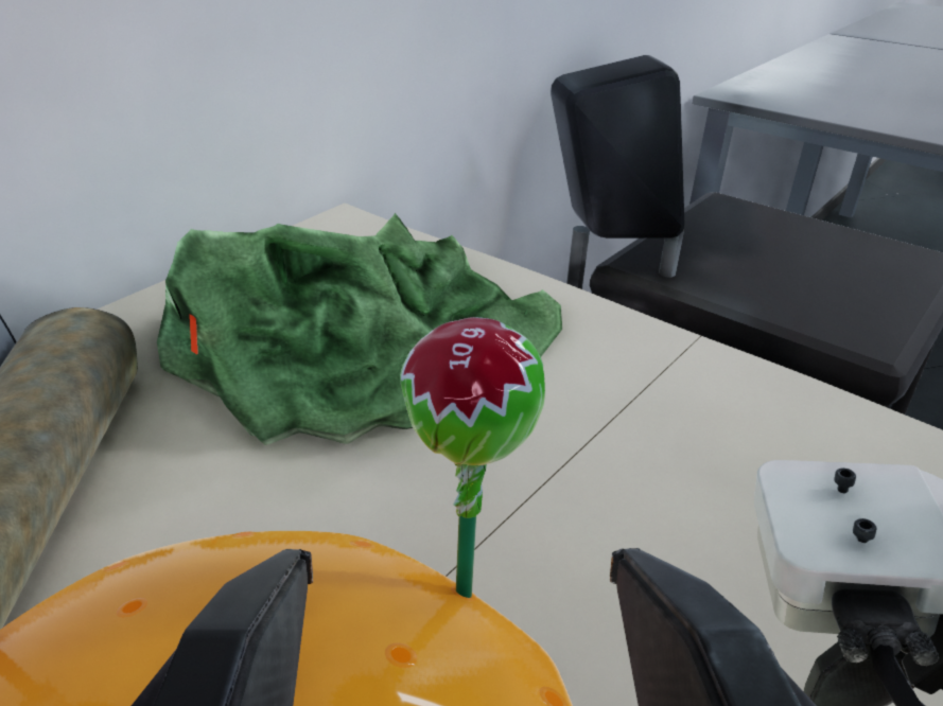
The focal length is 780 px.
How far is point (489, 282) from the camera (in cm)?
68.9
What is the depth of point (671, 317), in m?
0.997
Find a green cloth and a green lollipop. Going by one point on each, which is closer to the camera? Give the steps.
Green cloth: at (230, 283), depth ≈ 55.0 cm
Green lollipop: at (493, 391), depth ≈ 13.4 cm
Depths: 13.4 < 55.0
Closer: green lollipop
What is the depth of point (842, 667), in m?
0.276
